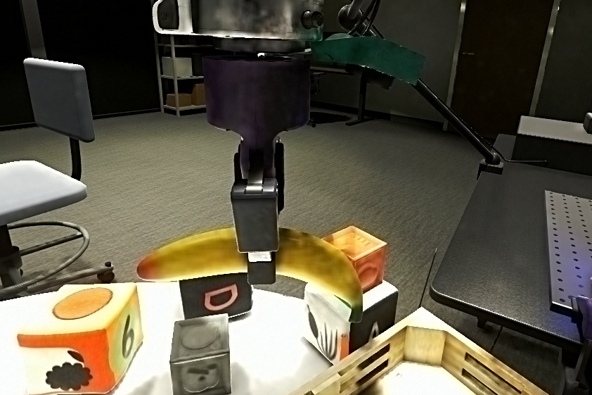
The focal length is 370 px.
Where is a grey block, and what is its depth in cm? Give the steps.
Pixel: (211, 344)
Edges: (169, 361), (230, 358)
Apparent size = sqrt((230 - 169)**2 + (361 - 358)**2) = 61 px
Physical size ~ 5.5 cm
Depth = focal length * physical size / apparent size = 370 * 5.5 / 61 = 33.4 cm
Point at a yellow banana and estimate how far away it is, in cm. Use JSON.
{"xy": [324, 261], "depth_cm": 29.3}
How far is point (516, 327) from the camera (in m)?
0.460
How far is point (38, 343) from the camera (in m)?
0.330
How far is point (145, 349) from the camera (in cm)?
41.6
